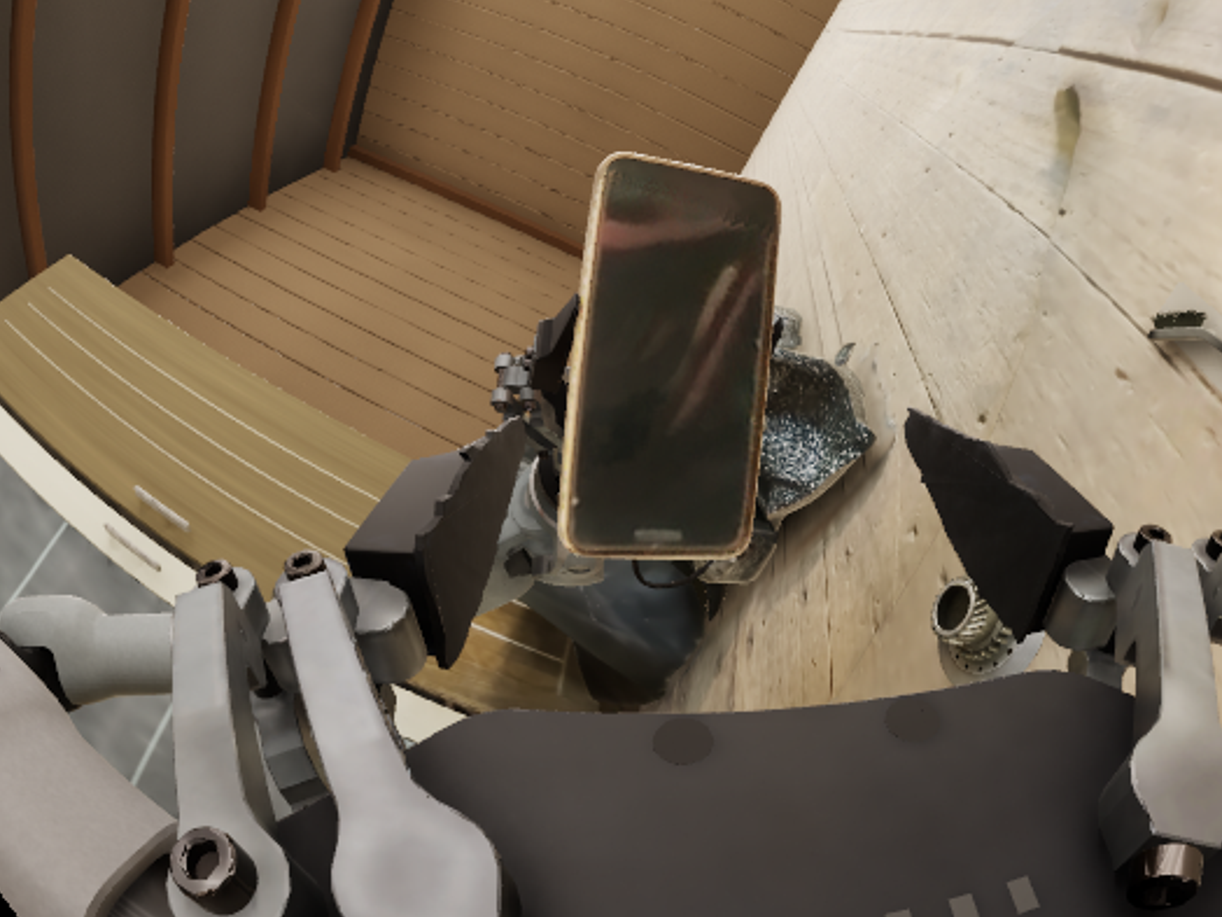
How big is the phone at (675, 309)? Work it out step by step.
Real size ≈ 15.4 cm
Opposite edges: (650, 559), (690, 163)
Size in the image = √((690 - 650)² + (559 - 163)²) = 398 px
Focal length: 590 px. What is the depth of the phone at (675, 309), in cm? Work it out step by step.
Distance = focal length × real size / size in the image = 590 × 15.4 / 398 = 22.8 cm
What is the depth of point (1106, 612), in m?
0.06
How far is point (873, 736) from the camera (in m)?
0.04
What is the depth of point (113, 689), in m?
0.33
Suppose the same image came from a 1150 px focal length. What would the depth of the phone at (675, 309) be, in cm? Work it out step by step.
Distance = focal length × real size / size in the image = 1150 × 15.4 / 398 = 44.5 cm
